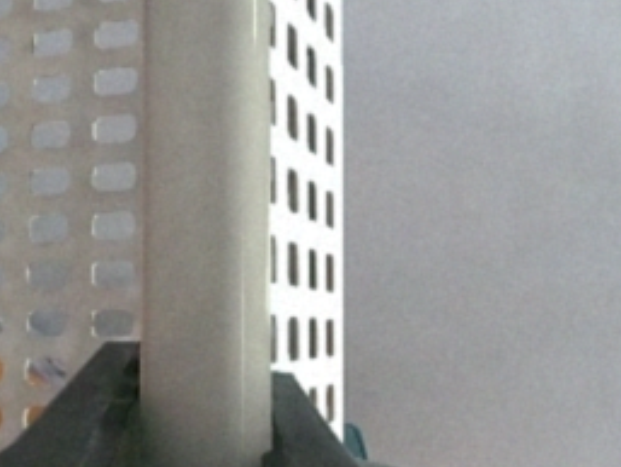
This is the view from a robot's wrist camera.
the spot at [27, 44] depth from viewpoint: 252 millimeters.
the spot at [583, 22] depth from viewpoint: 408 millimeters.
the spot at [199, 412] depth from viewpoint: 113 millimeters.
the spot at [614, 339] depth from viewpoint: 611 millimeters.
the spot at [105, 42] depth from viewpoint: 454 millimeters.
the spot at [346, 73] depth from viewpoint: 451 millimeters.
